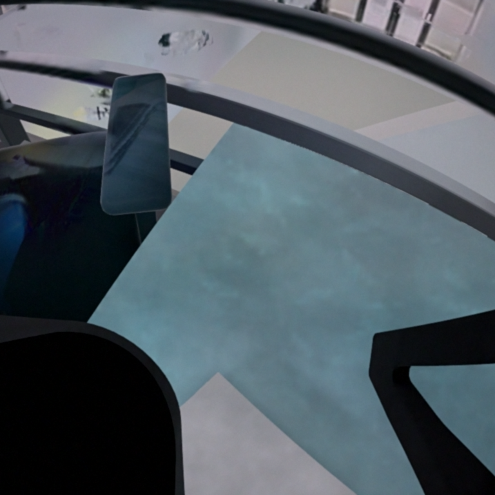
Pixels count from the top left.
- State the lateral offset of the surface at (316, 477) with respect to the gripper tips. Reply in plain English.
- Something like 4.7 centimeters to the right.
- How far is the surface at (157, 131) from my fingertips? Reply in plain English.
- 36.4 centimeters in a straight line.
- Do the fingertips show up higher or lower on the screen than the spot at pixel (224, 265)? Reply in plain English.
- In the picture, the fingertips appear lower than the spot at pixel (224, 265).
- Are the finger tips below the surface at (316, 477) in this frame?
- No.
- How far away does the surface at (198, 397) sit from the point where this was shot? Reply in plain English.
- 14.2 centimeters.
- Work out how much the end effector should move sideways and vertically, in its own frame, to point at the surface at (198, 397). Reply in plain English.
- Move the gripper 0.5 centimeters to the left and 3.7 centimeters down.
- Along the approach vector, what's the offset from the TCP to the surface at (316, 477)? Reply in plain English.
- Approx. 2.3 centimeters.
